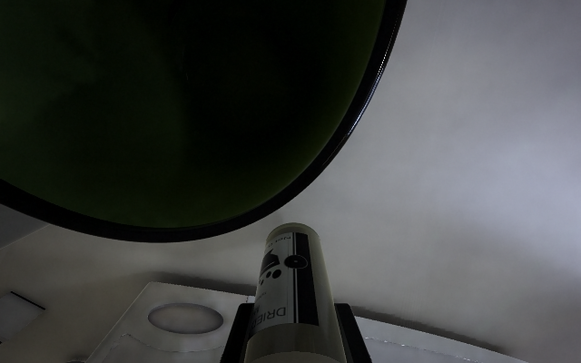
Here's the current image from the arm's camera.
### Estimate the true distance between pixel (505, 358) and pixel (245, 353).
That's roughly 14.8in.

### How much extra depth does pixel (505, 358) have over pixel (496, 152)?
Pixel (505, 358) is 3.4in farther back.

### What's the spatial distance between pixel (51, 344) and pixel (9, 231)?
approx 11.0in

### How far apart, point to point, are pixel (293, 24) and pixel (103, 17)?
Best guess: 3.3in.

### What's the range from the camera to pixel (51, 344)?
Approximately 9.7in.

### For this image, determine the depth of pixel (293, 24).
Around 3.8in.

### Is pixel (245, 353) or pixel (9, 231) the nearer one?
That's pixel (245, 353).

